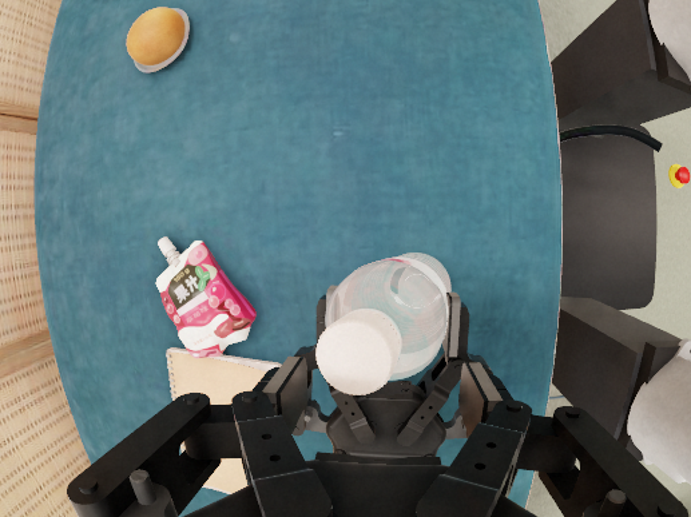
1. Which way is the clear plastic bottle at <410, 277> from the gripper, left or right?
I'm going with right.
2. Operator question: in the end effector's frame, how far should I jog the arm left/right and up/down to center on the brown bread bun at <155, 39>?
The gripper should go 25.4 centimetres left and 28.3 centimetres up.
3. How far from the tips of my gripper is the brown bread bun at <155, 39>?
Close to 41.9 centimetres.
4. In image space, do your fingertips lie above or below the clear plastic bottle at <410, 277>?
The fingertips appear below the clear plastic bottle at <410, 277> in the frame.
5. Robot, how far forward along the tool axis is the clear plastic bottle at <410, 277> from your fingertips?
4.5 centimetres ahead.
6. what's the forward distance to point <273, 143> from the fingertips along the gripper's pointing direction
Approx. 21.8 centimetres.
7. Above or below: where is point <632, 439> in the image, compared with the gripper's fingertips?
In the image, point <632, 439> is below the gripper's fingertips.
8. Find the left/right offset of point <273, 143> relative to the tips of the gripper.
Probably 11.8 centimetres left.
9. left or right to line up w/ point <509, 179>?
For point <509, 179>, it's right.
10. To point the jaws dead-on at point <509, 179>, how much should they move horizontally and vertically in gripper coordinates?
The alignment correction needed for point <509, 179> in gripper coordinates is 12.3 centimetres right and 11.2 centimetres up.
